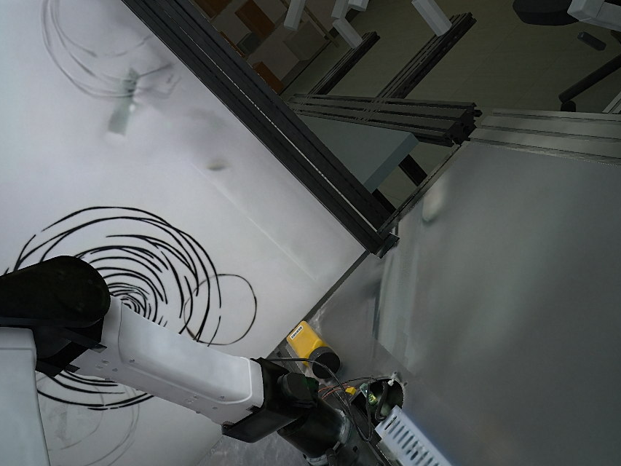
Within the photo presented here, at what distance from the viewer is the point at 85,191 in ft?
2.977

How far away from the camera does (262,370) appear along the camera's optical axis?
2.207ft

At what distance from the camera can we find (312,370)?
85.6 cm

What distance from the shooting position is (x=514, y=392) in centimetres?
62.3

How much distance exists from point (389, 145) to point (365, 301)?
0.483 meters

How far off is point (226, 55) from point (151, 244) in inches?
13.13

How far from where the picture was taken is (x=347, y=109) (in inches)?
68.39

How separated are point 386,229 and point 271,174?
0.224 meters

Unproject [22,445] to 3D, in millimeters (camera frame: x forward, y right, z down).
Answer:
(433, -197, 145)

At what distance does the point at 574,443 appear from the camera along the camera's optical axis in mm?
539

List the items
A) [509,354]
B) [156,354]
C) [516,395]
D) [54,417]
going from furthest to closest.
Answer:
1. [54,417]
2. [509,354]
3. [516,395]
4. [156,354]

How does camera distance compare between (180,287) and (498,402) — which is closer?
(498,402)

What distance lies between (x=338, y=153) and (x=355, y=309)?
64.3cm

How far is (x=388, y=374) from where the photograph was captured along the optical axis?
2.578 feet

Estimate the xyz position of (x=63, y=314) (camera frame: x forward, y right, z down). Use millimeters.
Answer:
(493, -193, 64)

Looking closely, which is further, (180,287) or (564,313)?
(180,287)

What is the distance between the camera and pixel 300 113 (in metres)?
2.043
